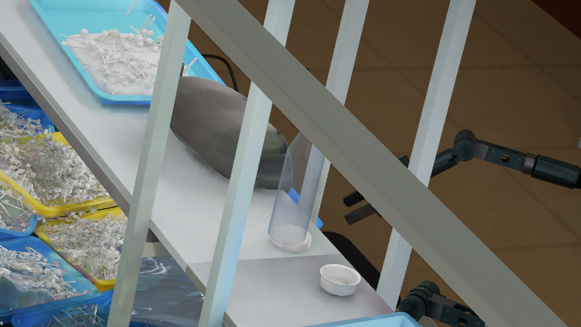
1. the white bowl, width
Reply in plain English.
For the white bowl, the width is 0.2 ft.
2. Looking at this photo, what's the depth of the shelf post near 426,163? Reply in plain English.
The camera sees the shelf post near 426,163 at a depth of 12.1 ft.
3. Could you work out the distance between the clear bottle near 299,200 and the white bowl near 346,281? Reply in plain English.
In the real scene, the clear bottle near 299,200 and the white bowl near 346,281 are separated by 0.5 ft, point to point.
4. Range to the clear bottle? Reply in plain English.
The camera depth at the clear bottle is 12.5 ft.
